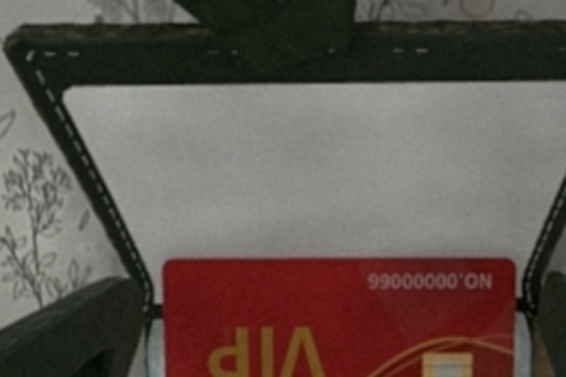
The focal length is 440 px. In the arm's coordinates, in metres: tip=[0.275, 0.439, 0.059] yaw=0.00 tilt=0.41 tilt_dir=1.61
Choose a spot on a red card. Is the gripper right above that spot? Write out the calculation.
Red card: pixel (330, 297)
Spot straight below the gripper: (343, 281)
Gap right in the picture: about -0.003 m
Gap up in the picture: about -0.003 m
Picture right, in the arm's axes = (cos(yaw), sin(yaw)) = (cos(0.00), sin(0.00)) = (1.000, 0.000)
Picture up, in the arm's axes = (-sin(yaw), cos(yaw)) = (0.000, 1.000)
Move = gap right * picture right + gap up * picture up = -0.003 * (1.000, 0.000) + (-0.003) * (0.000, 1.000) = (-0.003, -0.003) m
Goal = tip + move = (0.275, 0.439) + (-0.003, -0.003) = (0.272, 0.436) m
Length of the move = sqrt((-0.003)^2 + (-0.003)^2) = 0.004 m
Lined up (within 0.02 m)? 0.004 < 0.02, so yes
